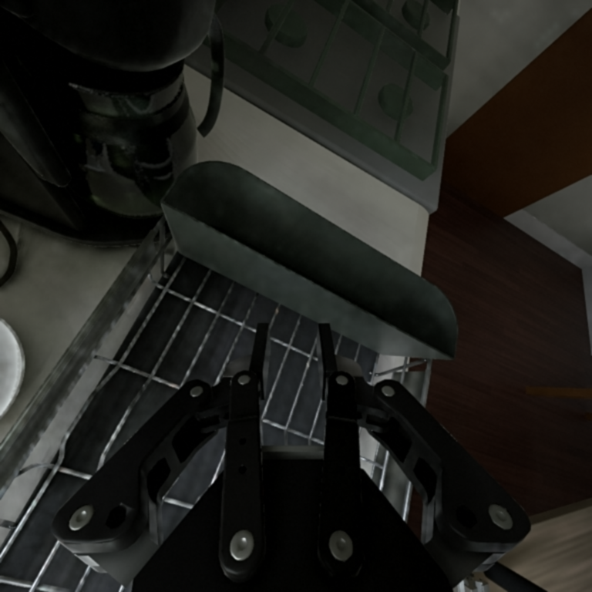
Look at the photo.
what depth is pixel (401,479) at
[A] 23.5 inches [B] 11.0 inches
Answer:
B
which of the dish rack at (64,374) and pixel (294,119) does the camera see from farther away
[A] the dish rack at (64,374) [B] pixel (294,119)
Answer:
B
Distance to the cutlery caddy at (349,293) exceeds distance to pixel (149,121) by how much?
[A] 1.7 inches [B] 3.2 inches [C] 1.0 inches [D] 5.9 inches
Answer:
D
Which is the more faraway one, pixel (248,20) or pixel (132,260)?
[A] pixel (132,260) [B] pixel (248,20)
Answer:
B
